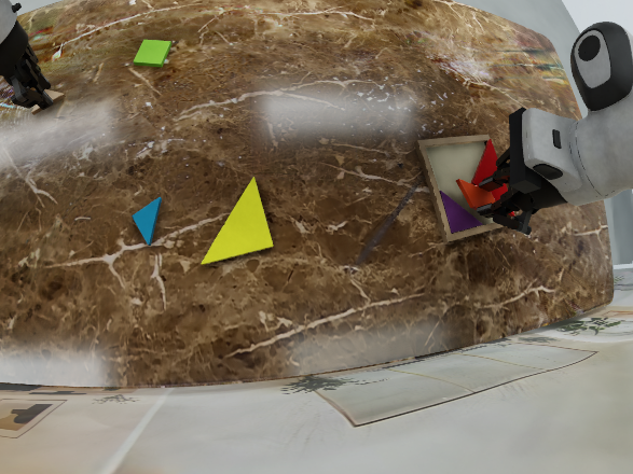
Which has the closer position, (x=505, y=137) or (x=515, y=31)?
(x=505, y=137)

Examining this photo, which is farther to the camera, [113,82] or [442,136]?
[442,136]

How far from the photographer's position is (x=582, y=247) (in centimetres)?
57.1

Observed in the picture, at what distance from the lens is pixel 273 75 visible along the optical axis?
0.472 m

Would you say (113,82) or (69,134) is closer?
(69,134)

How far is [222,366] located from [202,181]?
0.796ft

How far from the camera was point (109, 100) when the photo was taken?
0.413 meters

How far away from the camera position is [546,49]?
0.657 meters

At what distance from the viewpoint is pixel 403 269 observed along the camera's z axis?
18.40 inches

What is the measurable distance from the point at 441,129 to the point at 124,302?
54.0 cm

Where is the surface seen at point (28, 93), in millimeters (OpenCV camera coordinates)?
(-360, -197, 297)

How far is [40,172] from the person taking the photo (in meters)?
0.375

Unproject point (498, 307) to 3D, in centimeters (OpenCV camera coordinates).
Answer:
(30.2, 10.9, 49.7)

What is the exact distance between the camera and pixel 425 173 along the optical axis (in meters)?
0.495

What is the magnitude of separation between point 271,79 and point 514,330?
1.845 ft

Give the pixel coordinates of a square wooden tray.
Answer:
[434, 154]

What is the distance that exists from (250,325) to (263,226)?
127mm

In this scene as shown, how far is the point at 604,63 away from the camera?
210 mm
